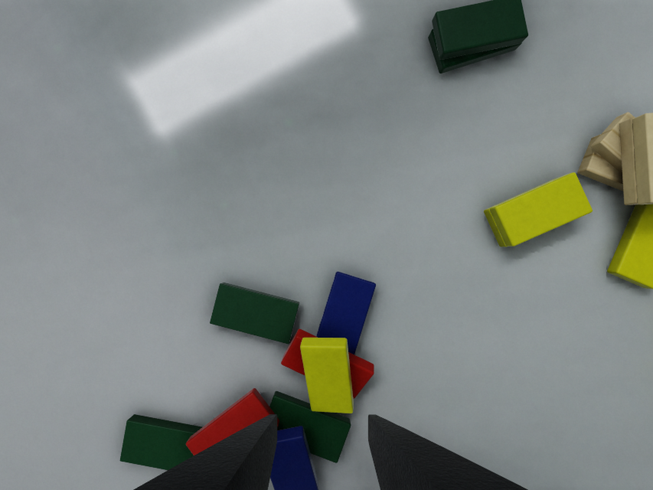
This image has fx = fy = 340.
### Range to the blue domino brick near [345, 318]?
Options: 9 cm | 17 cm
17 cm

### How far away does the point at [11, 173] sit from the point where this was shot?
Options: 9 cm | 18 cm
18 cm

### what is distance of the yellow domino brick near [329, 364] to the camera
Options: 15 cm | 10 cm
15 cm

